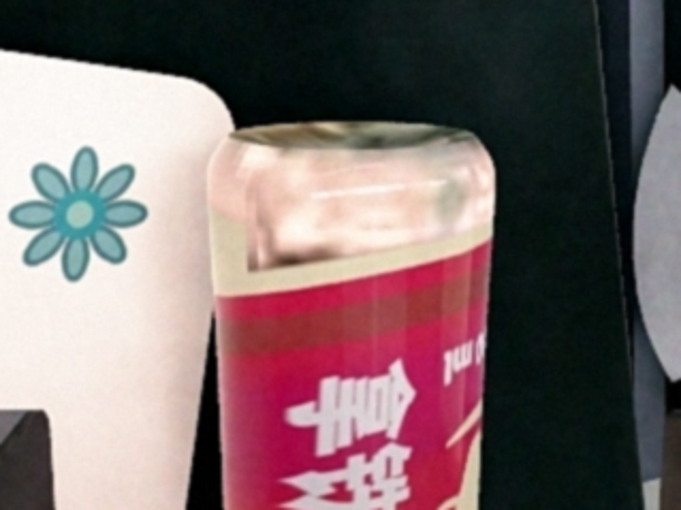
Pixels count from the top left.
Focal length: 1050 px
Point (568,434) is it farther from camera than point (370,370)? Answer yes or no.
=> Yes
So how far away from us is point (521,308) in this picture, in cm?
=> 26.5
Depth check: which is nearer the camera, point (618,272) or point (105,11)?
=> point (105,11)
